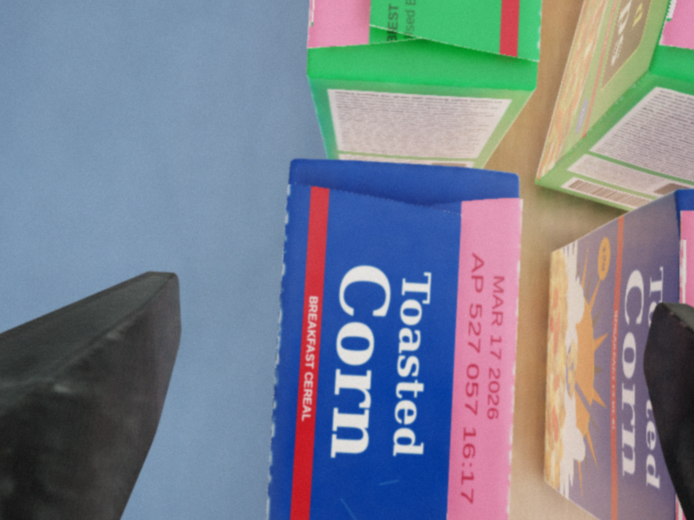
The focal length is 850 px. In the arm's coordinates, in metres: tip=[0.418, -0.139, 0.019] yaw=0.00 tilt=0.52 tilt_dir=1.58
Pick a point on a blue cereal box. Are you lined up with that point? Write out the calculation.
Blue cereal box: at (392, 271)
Spot straight below the gripper: (403, 332)
Gap right in the image ≈ -0.002 m
Gap up in the image ≈ 0.011 m
Image right, in the arm's axes = (cos(yaw), sin(yaw)) = (cos(0.00), sin(0.00)) = (1.000, 0.000)
Image up, in the arm's axes = (-sin(yaw), cos(yaw)) = (0.000, 1.000)
Move = gap right × image right + gap up × image up = -0.002 × (1.000, 0.000) + 0.011 × (0.000, 1.000) = (-0.002, 0.011) m
New position = tip + move = (0.418, -0.139) + (-0.002, 0.011) = (0.416, -0.128) m
Distance to move = √((-0.002)² + 0.011²) = 0.011 m
Lined up (within 0.02 m)? 0.011 < 0.02, so yes
